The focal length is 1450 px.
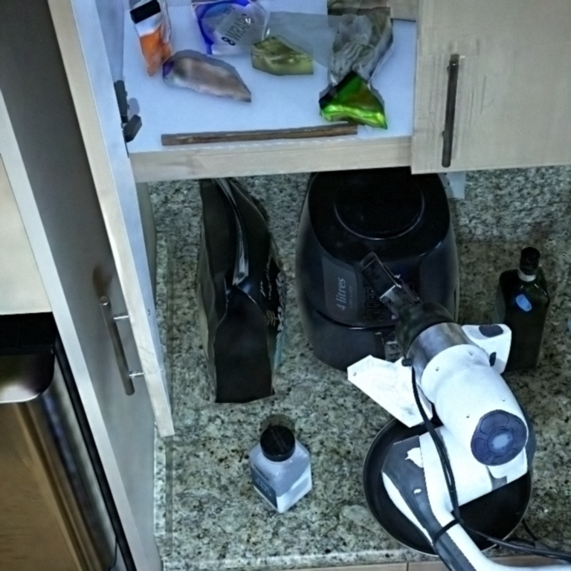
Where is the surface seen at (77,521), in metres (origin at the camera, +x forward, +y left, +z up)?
(1.848, 0.265, -0.301)

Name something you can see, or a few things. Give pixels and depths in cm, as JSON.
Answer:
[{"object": "cabinet door", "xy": [128, 244], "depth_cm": 147.7}]

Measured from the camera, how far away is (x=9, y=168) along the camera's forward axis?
138.2 cm

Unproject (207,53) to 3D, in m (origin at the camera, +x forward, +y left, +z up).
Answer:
(2.081, 0.112, 0.332)

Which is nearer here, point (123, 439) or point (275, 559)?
point (123, 439)

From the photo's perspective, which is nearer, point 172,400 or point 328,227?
point 328,227

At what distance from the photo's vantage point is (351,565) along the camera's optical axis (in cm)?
236.0

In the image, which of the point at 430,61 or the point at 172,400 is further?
the point at 172,400

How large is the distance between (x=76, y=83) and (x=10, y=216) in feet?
0.738

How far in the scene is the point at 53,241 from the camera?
151.5 cm

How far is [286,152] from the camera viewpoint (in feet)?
6.569

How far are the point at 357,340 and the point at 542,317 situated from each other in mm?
306

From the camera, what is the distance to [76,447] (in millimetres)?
1740

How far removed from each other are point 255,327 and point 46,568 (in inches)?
22.96

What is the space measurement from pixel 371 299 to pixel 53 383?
32.34 inches

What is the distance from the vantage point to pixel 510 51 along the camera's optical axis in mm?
1830

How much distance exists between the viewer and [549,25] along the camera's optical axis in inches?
70.61

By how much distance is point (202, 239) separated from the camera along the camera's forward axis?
8.093ft
